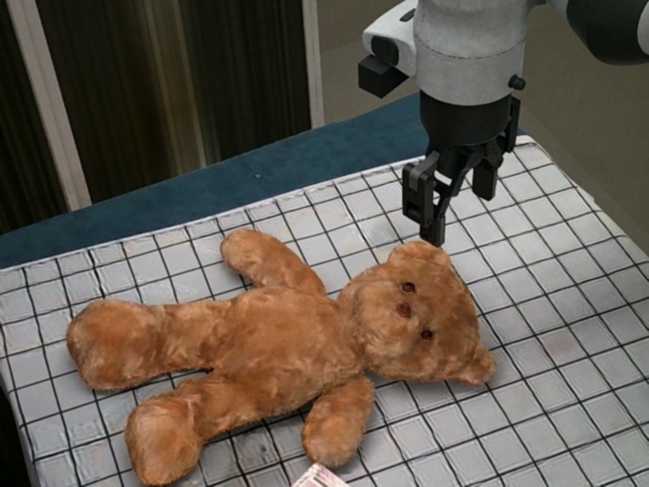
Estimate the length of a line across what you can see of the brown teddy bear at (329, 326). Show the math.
Real size ~ 36.4 cm
Endpoints: (124, 428), (451, 267)
Size in pixels = sqrt((451 - 124)**2 + (428 - 267)**2) = 364 px
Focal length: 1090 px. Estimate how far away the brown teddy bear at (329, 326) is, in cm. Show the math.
Depth = focal length * real size / size in pixels = 1090 * 36.4 / 364 = 109.0 cm
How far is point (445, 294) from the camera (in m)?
1.100
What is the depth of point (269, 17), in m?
1.813
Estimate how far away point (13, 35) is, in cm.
147.5
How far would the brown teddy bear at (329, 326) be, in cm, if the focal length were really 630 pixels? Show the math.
Depth = focal length * real size / size in pixels = 630 * 36.4 / 364 = 63.0 cm
